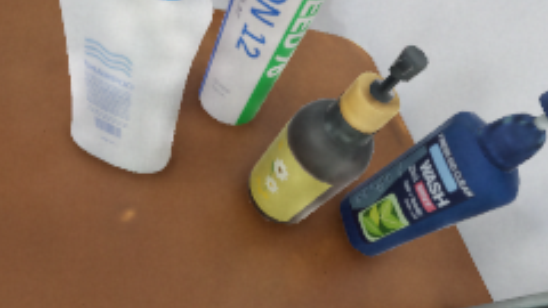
> Who is nearer to the camera, the dark blue bottle seen at 403,206 or the dark grey pump bottle seen at 316,160?
dark grey pump bottle
> Hey, how wide's the dark grey pump bottle seen at 316,160? Use cm. Digits only.
6.7
> Looking at the dark blue bottle seen at 403,206, how wide is it? Use cm. Digits only.
7.0
> Please determine how far apart the dark blue bottle seen at 403,206 and the dark grey pump bottle seen at 316,160 are. Use cm. Digits only.
10.4
